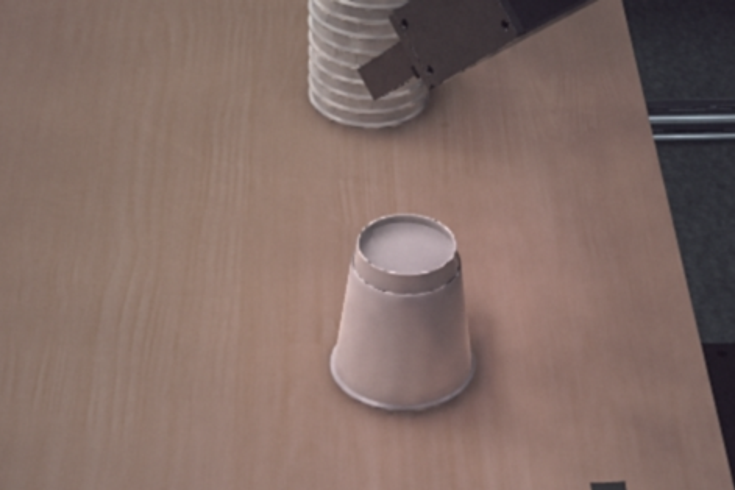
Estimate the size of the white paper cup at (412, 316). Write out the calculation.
True size ~ 11.6 cm
Endpoints: (393, 410), (433, 218)
Size in the image = sqrt((433 - 393)**2 + (410 - 218)**2) = 196 px
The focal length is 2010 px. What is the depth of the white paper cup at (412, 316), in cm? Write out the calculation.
Distance from the camera = focal length * true size / size in the image = 2010 * 11.6 / 196 = 119.0 cm
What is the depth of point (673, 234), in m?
1.35
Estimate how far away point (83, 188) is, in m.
1.36
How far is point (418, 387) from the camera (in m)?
1.19
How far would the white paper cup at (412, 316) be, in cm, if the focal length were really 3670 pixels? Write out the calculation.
Distance from the camera = focal length * true size / size in the image = 3670 * 11.6 / 196 = 217.2 cm
